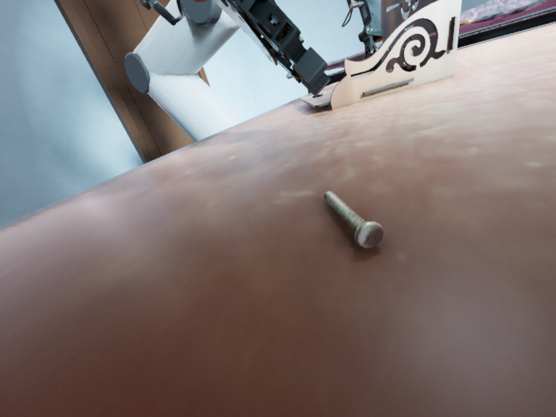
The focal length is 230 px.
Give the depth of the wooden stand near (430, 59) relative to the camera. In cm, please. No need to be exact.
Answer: around 28 cm
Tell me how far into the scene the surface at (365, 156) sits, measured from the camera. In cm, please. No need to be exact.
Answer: around 13 cm
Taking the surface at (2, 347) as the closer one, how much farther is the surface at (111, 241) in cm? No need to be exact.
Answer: around 5 cm
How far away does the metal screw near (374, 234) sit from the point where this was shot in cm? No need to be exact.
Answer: around 6 cm
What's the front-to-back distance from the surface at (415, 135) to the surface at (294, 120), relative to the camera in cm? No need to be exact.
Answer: around 18 cm
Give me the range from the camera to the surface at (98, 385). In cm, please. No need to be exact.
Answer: around 5 cm
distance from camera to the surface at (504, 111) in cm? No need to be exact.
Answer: around 13 cm
